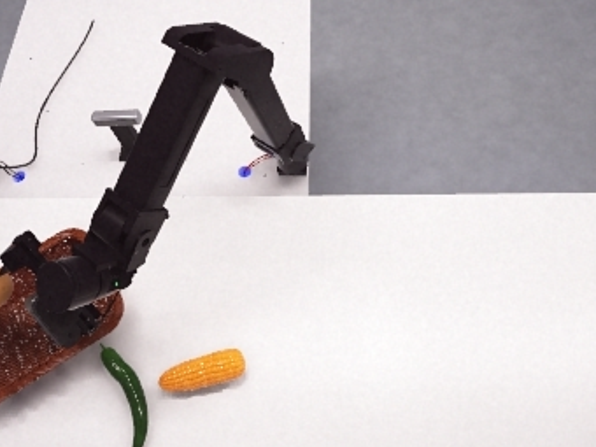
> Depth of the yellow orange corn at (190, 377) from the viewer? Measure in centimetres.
87.0
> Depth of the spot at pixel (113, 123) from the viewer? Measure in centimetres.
101.2
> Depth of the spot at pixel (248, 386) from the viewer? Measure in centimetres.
90.1
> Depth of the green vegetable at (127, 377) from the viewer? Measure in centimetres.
89.2
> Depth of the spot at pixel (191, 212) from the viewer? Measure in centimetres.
103.4
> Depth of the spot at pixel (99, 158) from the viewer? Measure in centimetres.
112.3
